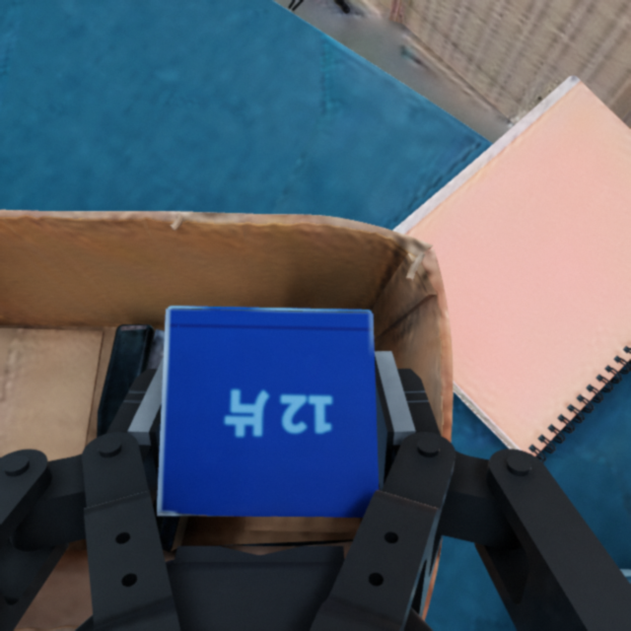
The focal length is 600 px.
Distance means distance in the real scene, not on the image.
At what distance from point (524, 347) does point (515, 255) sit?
0.185 ft

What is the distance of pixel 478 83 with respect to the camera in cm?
118.8

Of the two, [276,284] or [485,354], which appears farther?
[485,354]

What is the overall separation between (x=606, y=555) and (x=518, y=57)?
1137 millimetres

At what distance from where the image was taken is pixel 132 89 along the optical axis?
39.0cm

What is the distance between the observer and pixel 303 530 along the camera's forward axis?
1.029ft

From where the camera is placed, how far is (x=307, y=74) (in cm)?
39.7

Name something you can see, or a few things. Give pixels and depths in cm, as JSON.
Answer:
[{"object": "blue cookie box", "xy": [225, 403], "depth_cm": 12.4}]

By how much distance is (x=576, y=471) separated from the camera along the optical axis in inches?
13.14

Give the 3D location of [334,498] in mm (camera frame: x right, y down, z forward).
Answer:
(4, 37, 120)

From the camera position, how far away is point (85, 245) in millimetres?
230

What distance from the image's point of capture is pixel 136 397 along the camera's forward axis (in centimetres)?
15.5

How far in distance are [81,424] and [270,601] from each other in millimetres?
255

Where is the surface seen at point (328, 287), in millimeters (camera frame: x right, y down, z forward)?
(6, -13, 270)

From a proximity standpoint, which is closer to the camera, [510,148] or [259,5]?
[510,148]

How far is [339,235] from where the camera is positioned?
21.4cm

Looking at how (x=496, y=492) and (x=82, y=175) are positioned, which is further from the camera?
(x=82, y=175)

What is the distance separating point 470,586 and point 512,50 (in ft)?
3.337
